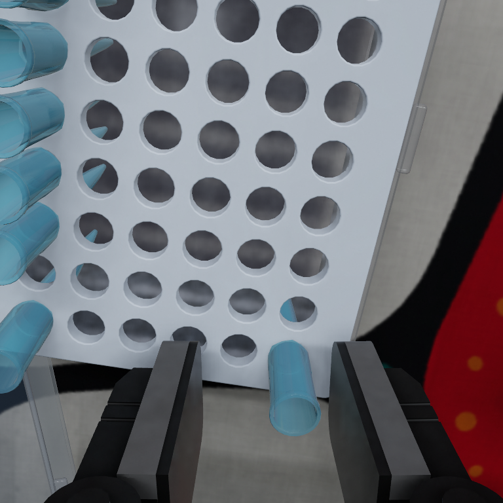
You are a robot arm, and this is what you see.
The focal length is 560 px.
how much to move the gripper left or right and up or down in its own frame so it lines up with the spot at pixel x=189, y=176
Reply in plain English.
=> Move 0.6 inches to the left and 1.5 inches up.
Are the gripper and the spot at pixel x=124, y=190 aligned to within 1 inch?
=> Nope.
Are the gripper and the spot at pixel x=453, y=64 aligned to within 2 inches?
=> Nope.
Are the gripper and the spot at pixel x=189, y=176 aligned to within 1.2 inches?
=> Nope.
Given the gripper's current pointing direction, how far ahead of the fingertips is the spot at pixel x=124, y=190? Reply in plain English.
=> Approximately 0.6 inches.
